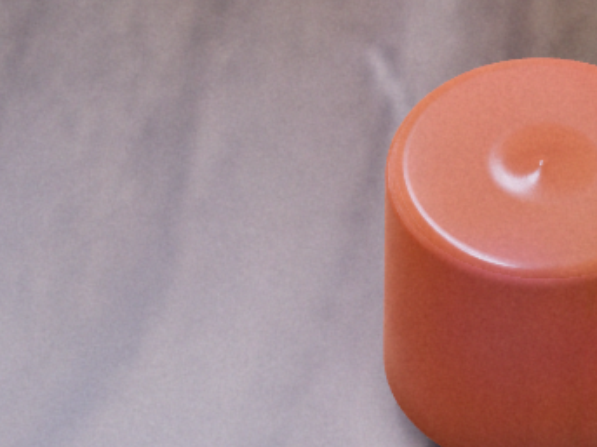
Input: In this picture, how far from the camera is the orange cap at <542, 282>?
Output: 34.8 centimeters
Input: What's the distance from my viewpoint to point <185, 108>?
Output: 39.6 centimeters
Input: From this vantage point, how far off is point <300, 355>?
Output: 37.5 centimeters
